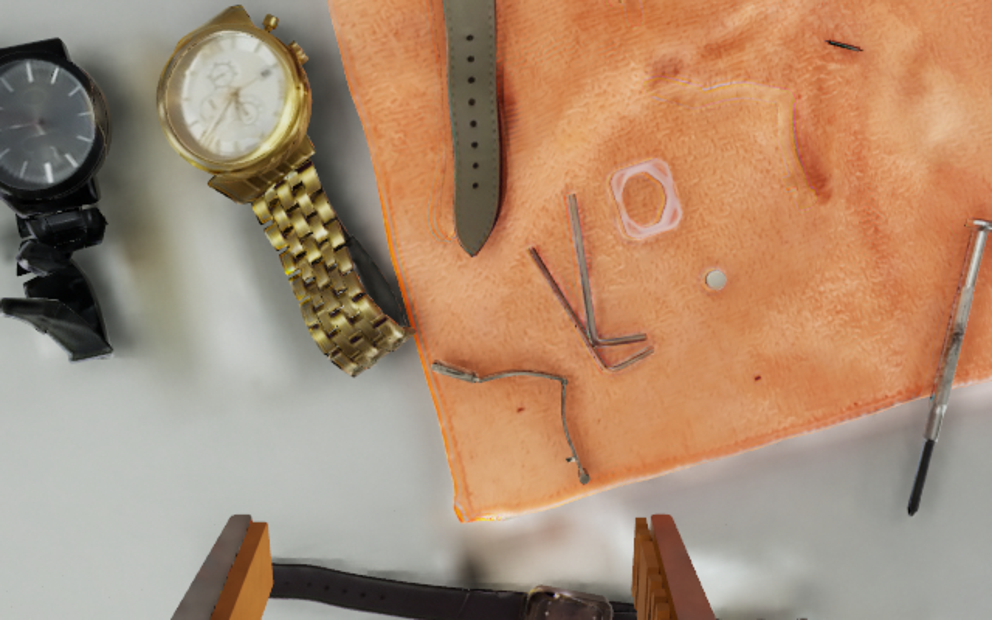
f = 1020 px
Distance from the fingertips to the big gold watch at (264, 146): 16.0 cm.
In the photo, the hex key at (577, 242) is found to the right of the gripper.
Depth aside, aligning with the leather strap watch at (473, 132) needs a move of 0.1 cm to the right and 5.1 cm up.
Between pixel (543, 468) and the small screwdriver at (966, 285), the closer to the fingers is pixel (543, 468).
Lining up the fingers on the black watch at (76, 143) means moving them 12.0 cm to the left and 5.0 cm up.
With the gripper as reference, the thin bent strip at (436, 365) sits to the left.
The left-right offset of pixel (963, 330) with respect to the end effector is 15.7 cm to the right.
The distance between the lens and the black watch at (76, 143) is 31.2 cm.
